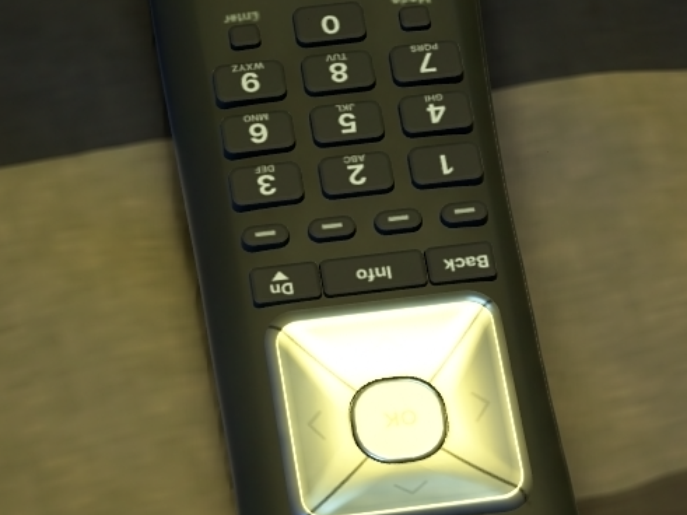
What depth would a depth sensor at the camera report for the spot at pixel (613, 514)? A rough figure will do. Around 54 cm
the camera and the spot at pixel (497, 337) less than 100 cm apart? (yes/no) Yes
distance from camera to the spot at pixel (53, 281)? A rough figure will do. Around 56 cm
What's the range from the camera to the spot at pixel (656, 205)? A rough figure will do. Around 57 cm
Distance of the spot at pixel (609, 122) from the lens? A rough figure will do. Around 57 cm
How far is the spot at pixel (613, 514) to the spot at pixel (497, 337)? A rough figure will do. Around 3 cm
So how far away from us is the spot at pixel (532, 480) in this picture? A rough figure will do. Around 52 cm
